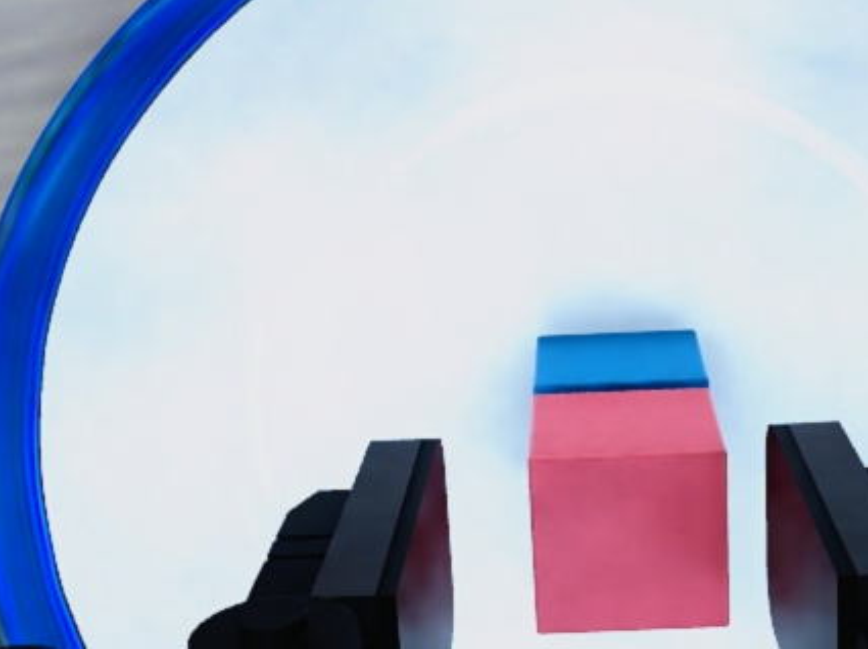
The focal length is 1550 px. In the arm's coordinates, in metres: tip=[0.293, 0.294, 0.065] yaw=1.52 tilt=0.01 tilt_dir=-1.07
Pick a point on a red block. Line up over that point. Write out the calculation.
Red block: pixel (617, 474)
Spot straight below the gripper: (607, 510)
Offset right in the image ≈ 0.001 m
Offset up in the image ≈ 0.004 m
Image right, in the arm's axes = (cos(yaw), sin(yaw)) = (cos(1.52), sin(1.52)) = (0.051, 0.999)
Image up, in the arm's axes = (-sin(yaw), cos(yaw)) = (-0.999, 0.051)
Move = offset right * image right + offset up * image up = 0.001 * (0.051, 0.999) + 0.004 * (-0.999, 0.051) = (-0.004, 0.001) m
New position = tip + move = (0.293, 0.294) + (-0.004, 0.001) = (0.289, 0.295) m
Distance to move = sqrt((-0.004)^2 + 0.001^2) = 0.004 m
Lined up before the move (within 0.02 m)? 0.004 < 0.02, so yes
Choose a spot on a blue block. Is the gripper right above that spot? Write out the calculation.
Blue block: pixel (583, 366)
Spot straight below the gripper: (607, 510)
Offset right in the image ≈ -0.002 m
Offset up in the image ≈ 0.006 m
Image right, in the arm's axes = (cos(yaw), sin(yaw)) = (cos(1.52), sin(1.52)) = (0.051, 0.999)
Image up, in the arm's axes = (-sin(yaw), cos(yaw)) = (-0.999, 0.051)
Move = offset right * image right + offset up * image up = -0.002 * (0.051, 0.999) + 0.006 * (-0.999, 0.051) = (-0.006, -0.002) m
New position = tip + move = (0.293, 0.294) + (-0.006, -0.002) = (0.287, 0.292) m
Distance to move = sqrt((-0.006)^2 + (-0.002)^2) = 0.006 m
Lined up (within 0.02 m)? 0.006 < 0.02, so yes
